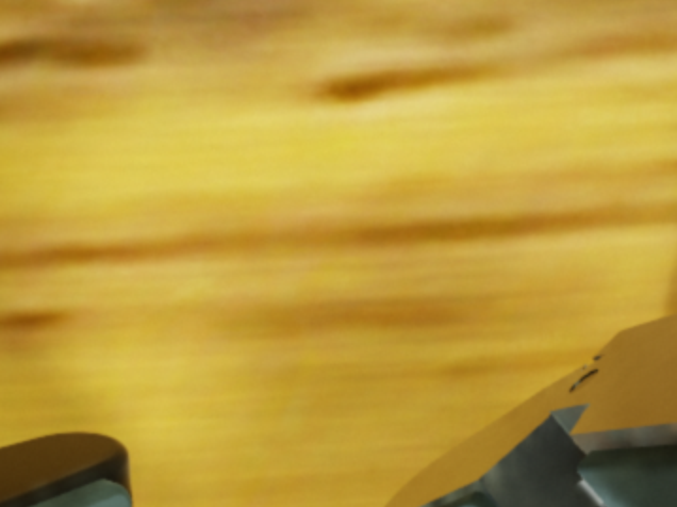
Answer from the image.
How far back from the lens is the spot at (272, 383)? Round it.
It's about 0.26 m away.
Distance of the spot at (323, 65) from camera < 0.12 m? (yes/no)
no
